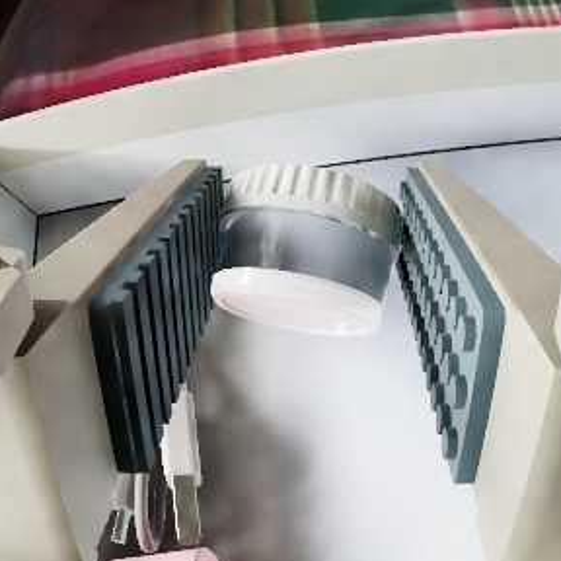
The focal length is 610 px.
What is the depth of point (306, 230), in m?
0.082
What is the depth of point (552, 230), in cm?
11.7
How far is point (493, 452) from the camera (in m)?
0.049
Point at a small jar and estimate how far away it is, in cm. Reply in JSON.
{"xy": [279, 263], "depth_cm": 8.2}
